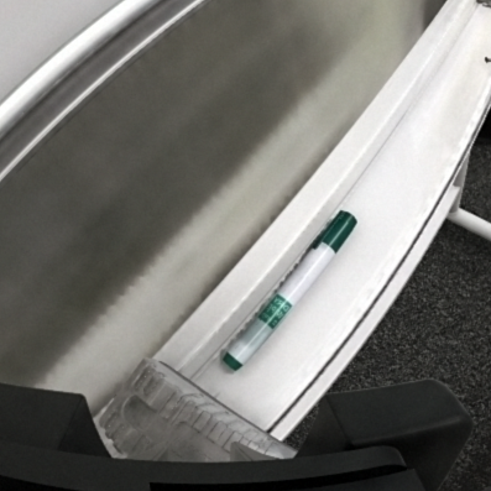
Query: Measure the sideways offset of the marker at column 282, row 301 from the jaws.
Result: Right: 5.7 cm
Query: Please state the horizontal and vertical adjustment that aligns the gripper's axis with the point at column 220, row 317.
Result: Right: 1.4 cm, then down: 1.4 cm
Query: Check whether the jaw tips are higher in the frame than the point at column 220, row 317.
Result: No
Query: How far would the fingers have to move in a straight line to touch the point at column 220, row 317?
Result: Around 13.2 cm
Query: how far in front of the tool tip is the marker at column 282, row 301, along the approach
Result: Around 13.2 cm
